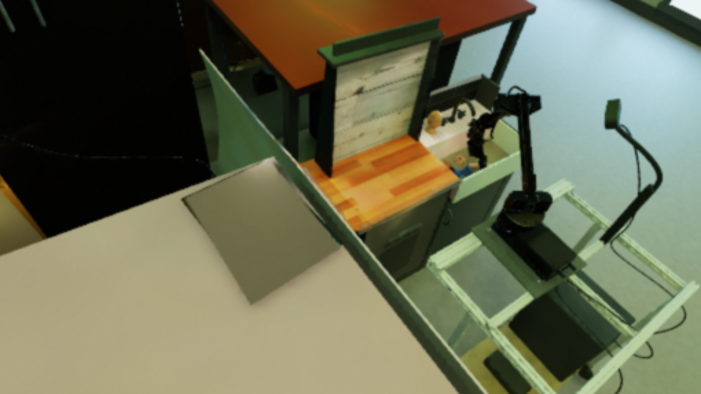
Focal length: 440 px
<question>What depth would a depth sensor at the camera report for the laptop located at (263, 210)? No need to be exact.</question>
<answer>About 95 cm</answer>
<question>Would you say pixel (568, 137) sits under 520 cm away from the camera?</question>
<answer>Yes</answer>
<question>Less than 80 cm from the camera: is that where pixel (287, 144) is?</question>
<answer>No</answer>
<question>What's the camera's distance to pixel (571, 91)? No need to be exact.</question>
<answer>About 272 cm</answer>
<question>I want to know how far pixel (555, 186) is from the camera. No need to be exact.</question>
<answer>About 127 cm</answer>
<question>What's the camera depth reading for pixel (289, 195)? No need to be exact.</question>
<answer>About 98 cm</answer>
